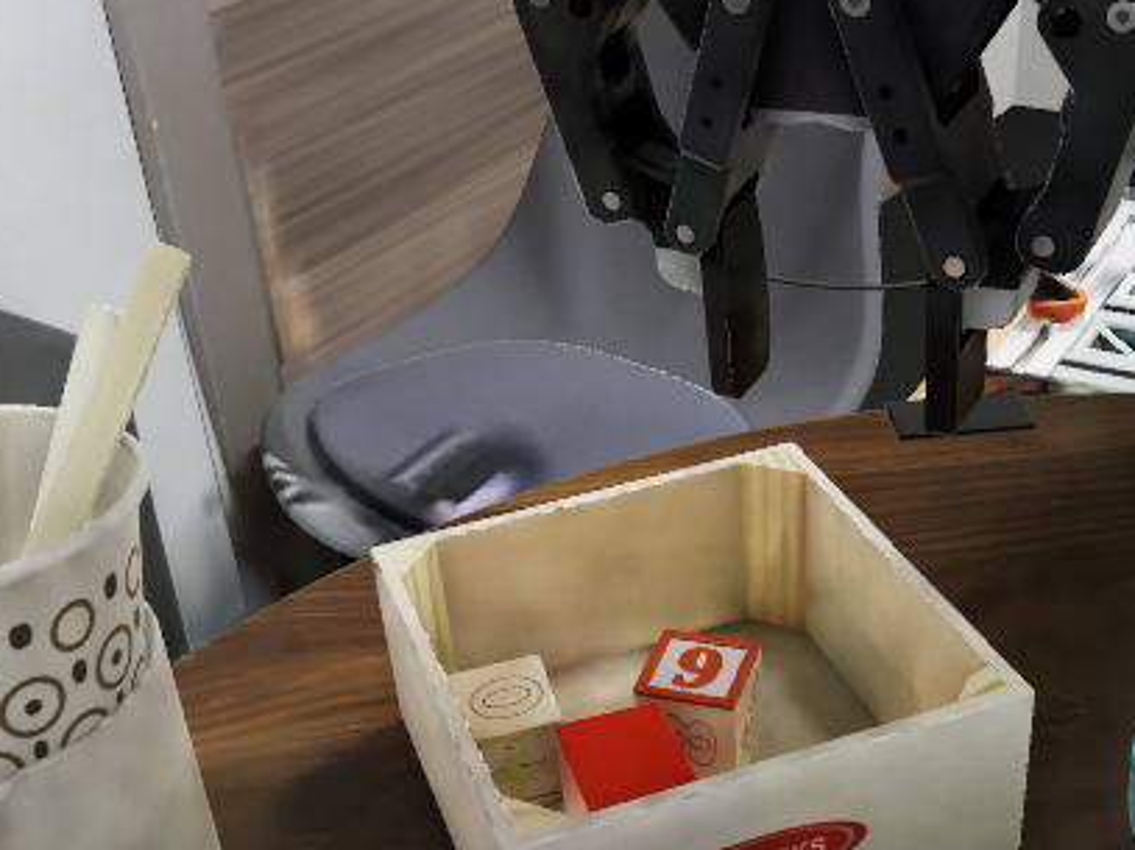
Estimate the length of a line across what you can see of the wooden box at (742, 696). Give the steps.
True size ~ 14.2 cm
Edges: (435, 798), (967, 623)
Apparent size = sqrt((967 - 435)**2 + (798 - 623)**2) = 560 px
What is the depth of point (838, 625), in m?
0.47
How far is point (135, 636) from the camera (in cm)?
33.5
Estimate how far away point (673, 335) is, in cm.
207.7
